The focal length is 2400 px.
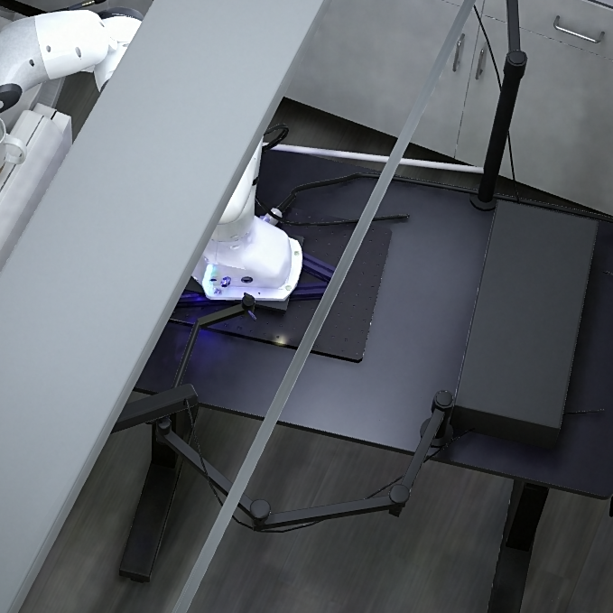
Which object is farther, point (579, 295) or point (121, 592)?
point (121, 592)

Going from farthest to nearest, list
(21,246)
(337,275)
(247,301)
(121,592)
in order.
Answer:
(121,592) > (247,301) > (21,246) > (337,275)

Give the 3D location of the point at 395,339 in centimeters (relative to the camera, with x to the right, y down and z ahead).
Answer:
(17.0, 6.2, 458.3)

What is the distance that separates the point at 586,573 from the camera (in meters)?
5.30

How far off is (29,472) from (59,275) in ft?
0.88

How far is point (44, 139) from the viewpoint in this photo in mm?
4622

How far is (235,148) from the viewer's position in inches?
119.37

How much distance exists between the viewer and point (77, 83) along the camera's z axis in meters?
5.90

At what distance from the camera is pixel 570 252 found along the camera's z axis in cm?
460.5

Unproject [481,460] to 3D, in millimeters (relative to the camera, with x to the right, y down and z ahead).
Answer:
(325, 286, 4460)

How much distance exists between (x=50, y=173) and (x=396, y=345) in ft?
2.48

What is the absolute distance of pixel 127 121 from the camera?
3.04 m

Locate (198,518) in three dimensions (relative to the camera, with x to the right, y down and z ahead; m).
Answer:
(-0.240, 0.469, 5.315)

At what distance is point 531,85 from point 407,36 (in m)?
0.30

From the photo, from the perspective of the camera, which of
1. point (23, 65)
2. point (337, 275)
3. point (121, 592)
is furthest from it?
point (121, 592)

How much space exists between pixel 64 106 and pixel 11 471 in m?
3.16

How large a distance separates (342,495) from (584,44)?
3.702ft

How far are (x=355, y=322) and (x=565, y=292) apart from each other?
0.40 m

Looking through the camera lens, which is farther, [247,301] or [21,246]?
[247,301]

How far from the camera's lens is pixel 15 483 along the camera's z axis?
9.112 feet

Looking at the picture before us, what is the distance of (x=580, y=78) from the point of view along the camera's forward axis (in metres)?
5.30

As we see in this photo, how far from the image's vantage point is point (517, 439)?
4.47m
